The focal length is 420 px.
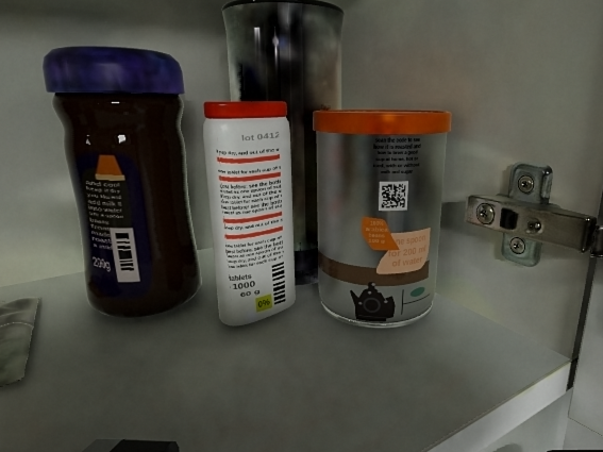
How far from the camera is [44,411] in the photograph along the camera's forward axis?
0.18 meters

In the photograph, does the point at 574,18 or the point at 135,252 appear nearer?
the point at 574,18

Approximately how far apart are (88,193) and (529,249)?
230 mm

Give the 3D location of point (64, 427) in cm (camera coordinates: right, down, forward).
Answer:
(-9.1, 7.8, 17.2)

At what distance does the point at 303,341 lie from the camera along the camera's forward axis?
0.725 feet

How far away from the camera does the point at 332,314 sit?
24.3cm

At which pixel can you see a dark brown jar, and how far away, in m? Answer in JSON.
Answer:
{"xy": [128, 273], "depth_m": 0.243}

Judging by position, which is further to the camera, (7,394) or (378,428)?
(7,394)

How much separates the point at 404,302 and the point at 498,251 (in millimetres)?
59

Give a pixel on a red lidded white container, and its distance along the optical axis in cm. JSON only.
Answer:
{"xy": [247, 194], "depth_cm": 22.0}

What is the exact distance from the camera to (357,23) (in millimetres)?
298

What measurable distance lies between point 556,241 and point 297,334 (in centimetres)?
13.7

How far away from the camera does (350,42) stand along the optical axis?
1.011ft

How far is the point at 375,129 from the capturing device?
197mm

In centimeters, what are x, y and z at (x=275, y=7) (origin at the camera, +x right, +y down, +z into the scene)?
(-1.3, -12.1, 23.6)

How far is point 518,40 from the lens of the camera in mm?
193

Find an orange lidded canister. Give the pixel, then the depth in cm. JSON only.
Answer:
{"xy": [378, 202], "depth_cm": 20.9}

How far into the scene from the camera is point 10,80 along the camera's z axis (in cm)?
28.0

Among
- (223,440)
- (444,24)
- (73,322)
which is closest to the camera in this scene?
(223,440)

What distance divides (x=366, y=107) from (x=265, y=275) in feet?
0.48
